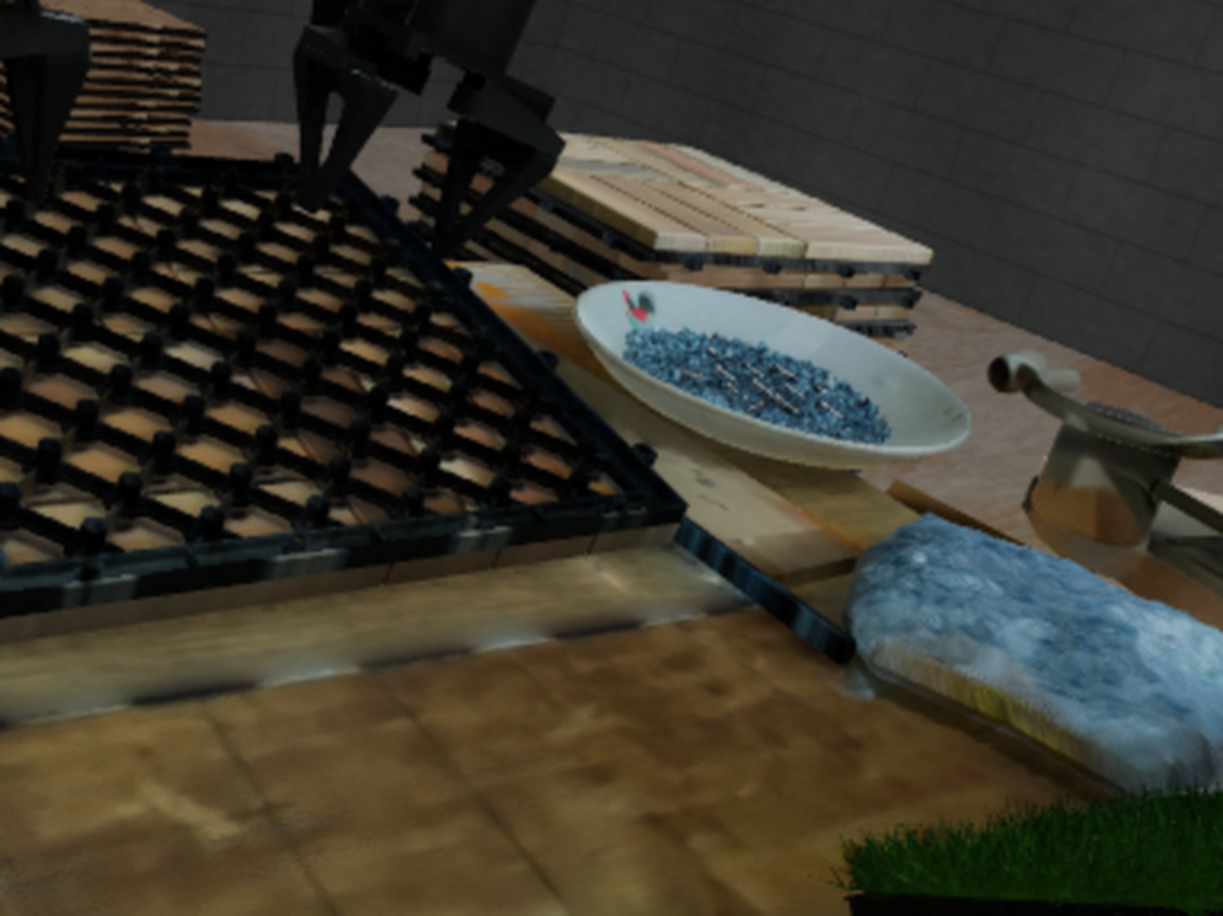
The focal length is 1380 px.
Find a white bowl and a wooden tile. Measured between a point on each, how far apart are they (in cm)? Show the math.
White bowl: at (614, 304), depth ~ 82.5 cm
Wooden tile: at (653, 189), depth ~ 108.5 cm
Difference across the image ~ 11.7 cm
Depth difference = 108.5 - 82.5 = 26.0 cm
Distance = sqrt(difference across the image**2 + depth difference**2) = sqrt(11.7**2 + 26.0**2) = 28.5 cm
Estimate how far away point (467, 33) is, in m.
0.67
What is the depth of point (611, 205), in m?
1.00
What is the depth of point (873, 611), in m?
0.55
